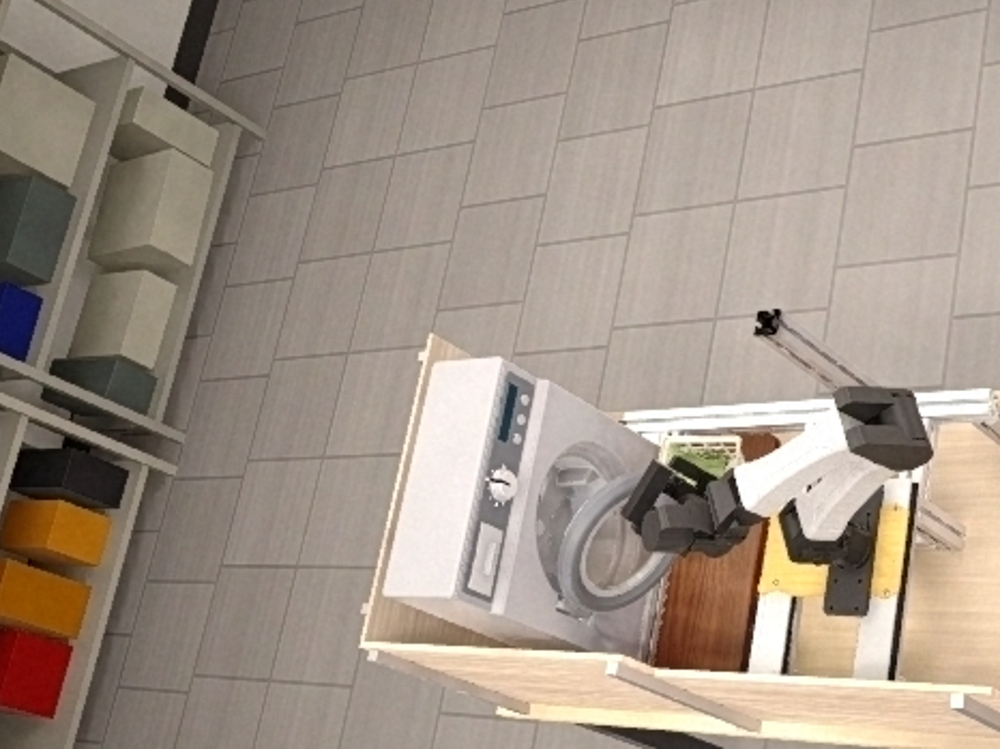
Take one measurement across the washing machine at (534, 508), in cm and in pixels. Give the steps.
Actual span ≈ 40.2 cm
Edges: (504, 643), (561, 388)
Span in pixels = √((561 - 504)² + (643 - 388)²) = 261 px
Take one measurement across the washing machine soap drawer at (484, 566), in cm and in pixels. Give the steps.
Actual span ≈ 9.8 cm
Edges: (479, 592), (492, 525)
Span in pixels = √((492 - 479)² + (592 - 525)²) = 68 px
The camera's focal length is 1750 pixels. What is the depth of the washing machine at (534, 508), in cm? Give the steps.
Depth = focal length · actual span / span in pixels = 1750 · 40.2 / 261 = 269.5 cm
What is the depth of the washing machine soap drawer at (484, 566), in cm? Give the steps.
Depth = focal length · actual span / span in pixels = 1750 · 9.8 / 68 = 252.2 cm
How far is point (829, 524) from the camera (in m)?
2.402
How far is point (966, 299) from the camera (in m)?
3.699
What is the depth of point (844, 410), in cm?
224.9
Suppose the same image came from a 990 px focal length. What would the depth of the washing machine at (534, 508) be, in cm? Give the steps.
Depth = focal length · actual span / span in pixels = 990 · 40.2 / 261 = 152.5 cm
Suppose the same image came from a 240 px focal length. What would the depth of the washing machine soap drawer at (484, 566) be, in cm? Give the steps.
Depth = focal length · actual span / span in pixels = 240 · 9.8 / 68 = 34.6 cm
